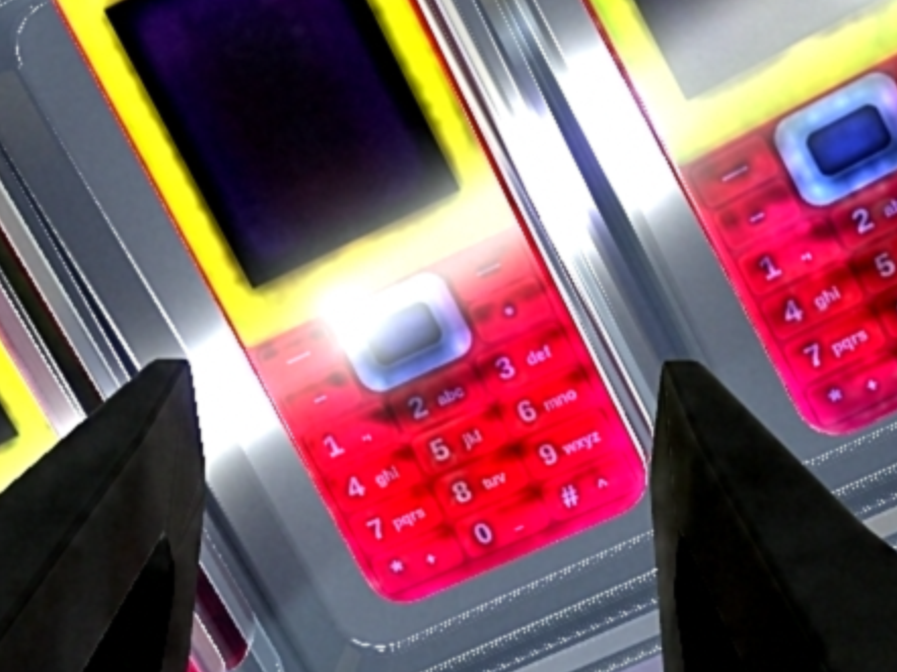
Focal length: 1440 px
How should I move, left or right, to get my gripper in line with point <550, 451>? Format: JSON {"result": "right"}
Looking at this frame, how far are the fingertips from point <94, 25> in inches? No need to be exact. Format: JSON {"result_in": 5}
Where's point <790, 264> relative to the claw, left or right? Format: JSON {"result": "right"}
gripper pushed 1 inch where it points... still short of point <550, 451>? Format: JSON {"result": true}
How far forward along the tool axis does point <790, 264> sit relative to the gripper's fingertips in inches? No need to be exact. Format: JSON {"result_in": 4}
